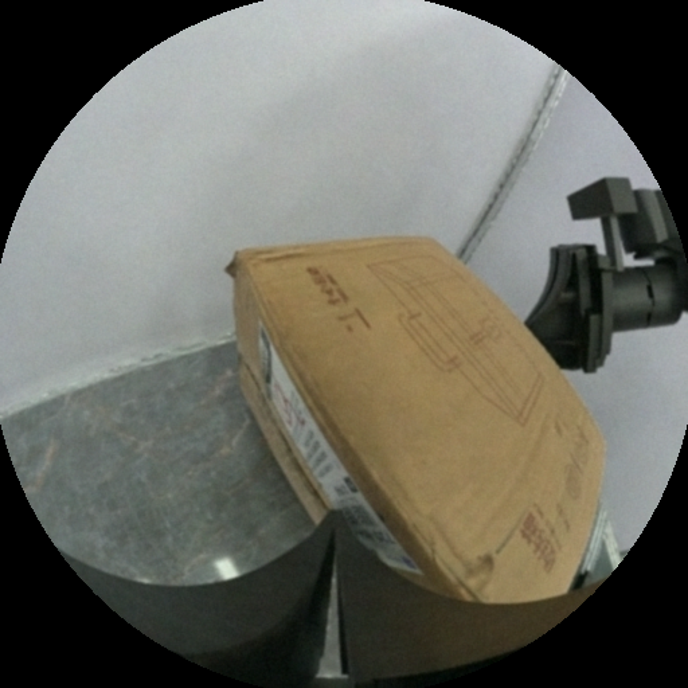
distance camera the point at 265,280 Answer: Estimated at 10.7cm.
distance from camera to the point at 432,393? Answer: That's 9.4cm.
Is the point at 523,336 at a shallower depth than the point at 466,418? Reply YES or NO. Answer: NO
